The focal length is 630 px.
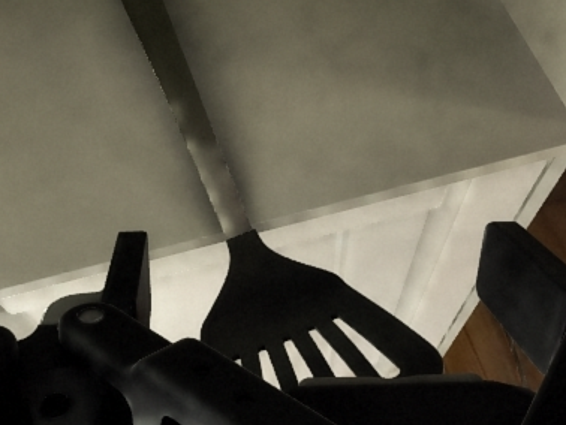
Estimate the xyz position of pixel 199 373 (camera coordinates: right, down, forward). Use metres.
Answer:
(-0.012, 0.024, 0.091)

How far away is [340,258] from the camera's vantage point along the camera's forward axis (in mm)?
389

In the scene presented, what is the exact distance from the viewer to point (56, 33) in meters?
0.349

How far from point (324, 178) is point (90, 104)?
13.0cm

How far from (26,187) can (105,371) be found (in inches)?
8.88

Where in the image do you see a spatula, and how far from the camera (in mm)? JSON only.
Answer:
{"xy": [277, 285], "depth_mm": 274}

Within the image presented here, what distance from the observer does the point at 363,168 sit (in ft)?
0.971

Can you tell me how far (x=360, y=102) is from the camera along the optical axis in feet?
1.033

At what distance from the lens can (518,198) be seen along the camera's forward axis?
359mm

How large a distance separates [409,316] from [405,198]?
20.3 centimetres

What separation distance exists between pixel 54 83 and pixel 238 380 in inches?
11.21

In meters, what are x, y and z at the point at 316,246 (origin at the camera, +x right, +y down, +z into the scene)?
(0.019, 0.020, 0.363)

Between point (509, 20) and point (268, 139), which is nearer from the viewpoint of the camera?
point (268, 139)

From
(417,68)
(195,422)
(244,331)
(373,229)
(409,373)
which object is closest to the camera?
(195,422)

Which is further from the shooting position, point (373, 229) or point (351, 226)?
point (373, 229)

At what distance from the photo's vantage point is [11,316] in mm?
333

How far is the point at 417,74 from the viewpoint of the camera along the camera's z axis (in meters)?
0.322

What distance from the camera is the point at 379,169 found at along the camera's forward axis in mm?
295
